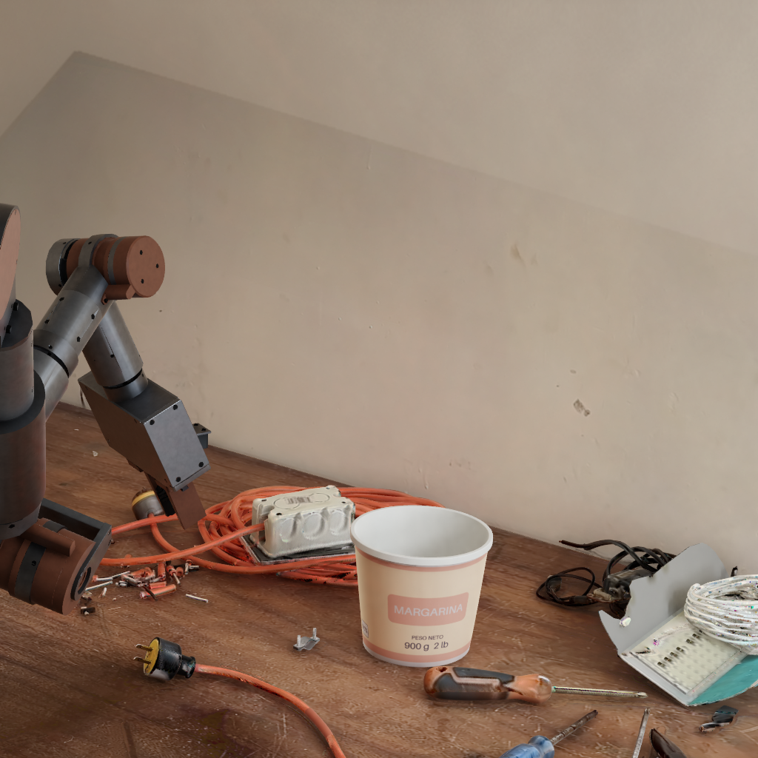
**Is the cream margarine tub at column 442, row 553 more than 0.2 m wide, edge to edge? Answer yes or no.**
No

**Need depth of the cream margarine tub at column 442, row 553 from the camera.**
2.07 m

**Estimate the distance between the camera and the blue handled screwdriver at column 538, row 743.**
1.81 m

